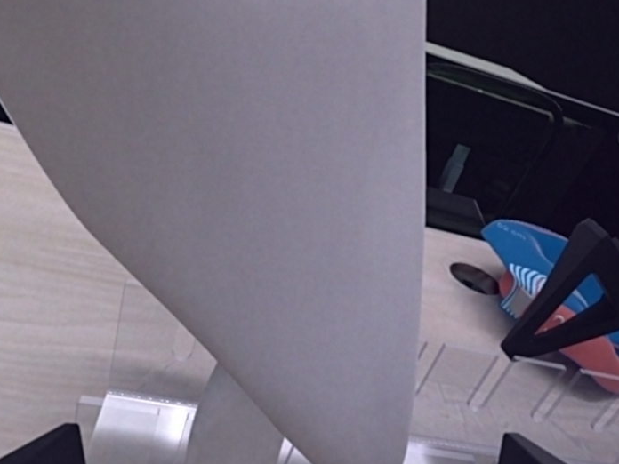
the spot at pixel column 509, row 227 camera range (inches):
18.8
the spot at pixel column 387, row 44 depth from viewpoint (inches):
2.5
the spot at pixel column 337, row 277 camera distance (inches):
2.6
